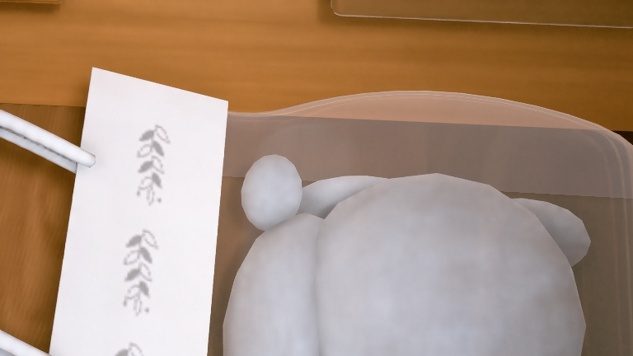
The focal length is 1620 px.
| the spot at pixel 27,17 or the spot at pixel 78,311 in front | The spot at pixel 78,311. |
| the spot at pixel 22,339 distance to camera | 682 mm. |
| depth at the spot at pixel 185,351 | 616 mm. |
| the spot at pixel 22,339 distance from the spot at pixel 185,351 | 99 mm. |
